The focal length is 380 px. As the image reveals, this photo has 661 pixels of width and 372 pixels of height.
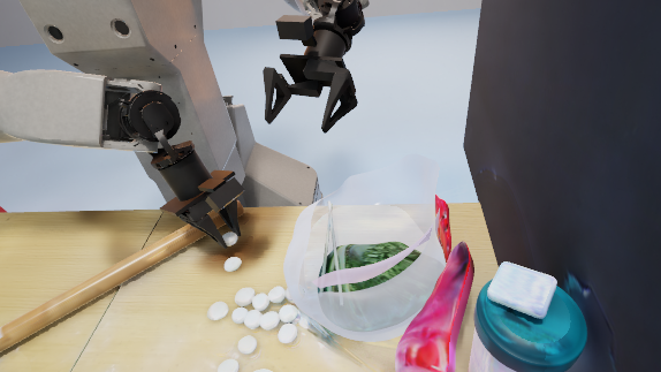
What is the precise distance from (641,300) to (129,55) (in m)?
0.767

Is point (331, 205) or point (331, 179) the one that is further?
point (331, 179)

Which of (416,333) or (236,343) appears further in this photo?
(236,343)

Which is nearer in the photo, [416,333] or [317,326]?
[416,333]

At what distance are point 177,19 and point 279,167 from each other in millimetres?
613

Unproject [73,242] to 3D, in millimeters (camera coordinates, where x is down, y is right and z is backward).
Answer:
(99, -454, -696)

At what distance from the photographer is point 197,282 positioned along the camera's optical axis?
0.597 meters

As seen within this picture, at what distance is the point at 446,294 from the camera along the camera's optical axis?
44.6cm

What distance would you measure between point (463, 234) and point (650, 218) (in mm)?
382

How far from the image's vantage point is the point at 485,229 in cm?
60.3

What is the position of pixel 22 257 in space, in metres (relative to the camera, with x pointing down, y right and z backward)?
(0.123, -0.531, -0.684)

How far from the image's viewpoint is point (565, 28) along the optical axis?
0.319m

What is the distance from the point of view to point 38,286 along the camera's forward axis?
24.85 inches

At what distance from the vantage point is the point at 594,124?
28.0cm

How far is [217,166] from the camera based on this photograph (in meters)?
0.909

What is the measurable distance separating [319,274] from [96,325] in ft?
1.070

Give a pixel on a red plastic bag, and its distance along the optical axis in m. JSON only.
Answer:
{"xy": [423, 338], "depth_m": 0.426}

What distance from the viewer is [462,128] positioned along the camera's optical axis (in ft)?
6.730
